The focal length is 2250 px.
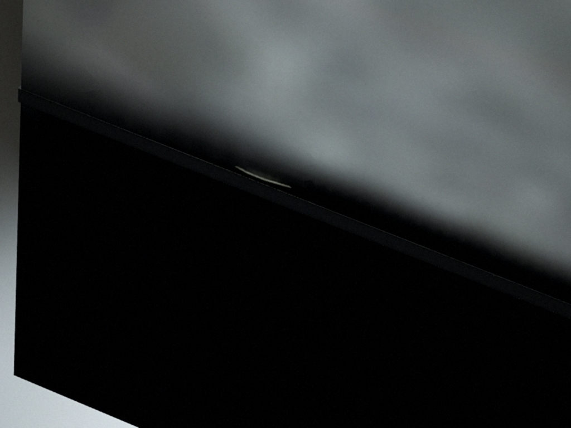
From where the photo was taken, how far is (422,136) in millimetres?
4097

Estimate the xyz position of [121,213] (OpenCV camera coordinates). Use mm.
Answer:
(-336, -2, 4592)

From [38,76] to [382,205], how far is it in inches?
28.86

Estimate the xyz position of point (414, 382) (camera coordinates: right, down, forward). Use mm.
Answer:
(262, 343, 4568)

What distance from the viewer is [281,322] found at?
4615 mm

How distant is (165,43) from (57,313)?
3.024 feet

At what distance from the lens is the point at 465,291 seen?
4325 mm

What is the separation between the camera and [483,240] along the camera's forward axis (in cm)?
421.1

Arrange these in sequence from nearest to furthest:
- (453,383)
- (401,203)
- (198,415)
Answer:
(401,203) → (453,383) → (198,415)

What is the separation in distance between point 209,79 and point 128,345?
871 mm

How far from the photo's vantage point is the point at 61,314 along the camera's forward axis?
4905 millimetres

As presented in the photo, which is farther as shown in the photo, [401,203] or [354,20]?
[401,203]

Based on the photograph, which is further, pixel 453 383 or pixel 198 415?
pixel 198 415

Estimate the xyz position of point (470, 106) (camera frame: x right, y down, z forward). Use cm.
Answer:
(33.0, -19.2, 399.7)

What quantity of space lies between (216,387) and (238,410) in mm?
73

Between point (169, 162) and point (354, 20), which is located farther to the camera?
point (169, 162)

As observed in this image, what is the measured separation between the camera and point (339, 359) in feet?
15.14

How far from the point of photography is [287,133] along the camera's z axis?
4.24 m

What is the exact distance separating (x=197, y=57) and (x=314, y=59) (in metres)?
0.25

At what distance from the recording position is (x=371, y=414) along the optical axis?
4.69 meters

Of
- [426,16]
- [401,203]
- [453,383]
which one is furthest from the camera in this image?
[453,383]

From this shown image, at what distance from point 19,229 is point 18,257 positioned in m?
0.09

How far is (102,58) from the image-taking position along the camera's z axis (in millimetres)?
4309
